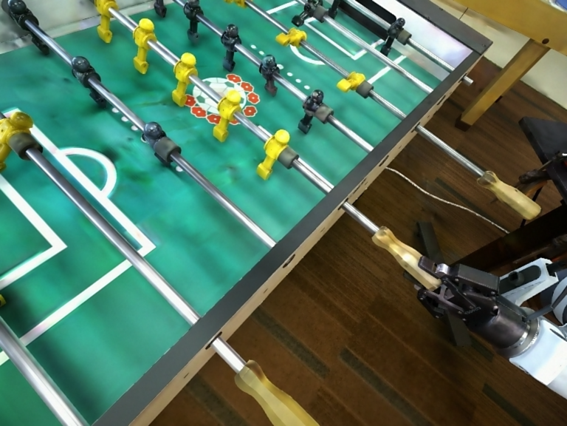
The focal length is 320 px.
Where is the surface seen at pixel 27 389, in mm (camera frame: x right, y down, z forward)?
(-314, 216, 388)

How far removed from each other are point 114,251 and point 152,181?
0.465 feet

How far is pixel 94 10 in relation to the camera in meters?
0.712

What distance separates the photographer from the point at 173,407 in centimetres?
102.3

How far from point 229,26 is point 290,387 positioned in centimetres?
112.3

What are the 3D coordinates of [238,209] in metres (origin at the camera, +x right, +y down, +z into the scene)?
(-0.068, -0.005, 0.484)

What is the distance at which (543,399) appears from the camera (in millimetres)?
1323

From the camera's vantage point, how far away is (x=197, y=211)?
1.837ft

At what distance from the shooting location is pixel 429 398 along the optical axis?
1.220m

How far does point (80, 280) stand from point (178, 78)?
40.1cm

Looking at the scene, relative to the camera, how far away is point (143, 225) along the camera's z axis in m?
0.524

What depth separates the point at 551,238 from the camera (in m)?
0.954

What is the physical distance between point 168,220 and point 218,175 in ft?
0.428

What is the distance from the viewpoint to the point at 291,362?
1.172m

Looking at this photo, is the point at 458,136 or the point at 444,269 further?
the point at 458,136

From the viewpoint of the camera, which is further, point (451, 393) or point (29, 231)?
point (451, 393)

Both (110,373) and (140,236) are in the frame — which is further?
(140,236)

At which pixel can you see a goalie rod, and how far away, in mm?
[36,371], 332 mm
